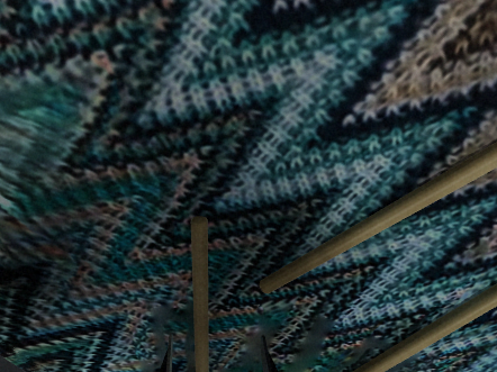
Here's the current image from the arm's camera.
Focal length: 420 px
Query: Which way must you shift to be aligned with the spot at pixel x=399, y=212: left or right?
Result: right
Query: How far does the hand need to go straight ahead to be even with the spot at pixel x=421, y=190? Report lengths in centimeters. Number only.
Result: 4.6
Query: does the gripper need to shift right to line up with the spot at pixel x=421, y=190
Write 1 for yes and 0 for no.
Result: 1
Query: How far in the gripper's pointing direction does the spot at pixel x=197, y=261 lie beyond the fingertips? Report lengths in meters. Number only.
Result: 0.041
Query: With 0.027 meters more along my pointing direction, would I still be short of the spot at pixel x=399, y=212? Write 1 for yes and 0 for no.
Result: 1
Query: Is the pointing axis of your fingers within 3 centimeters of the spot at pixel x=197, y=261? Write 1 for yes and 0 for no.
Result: 1
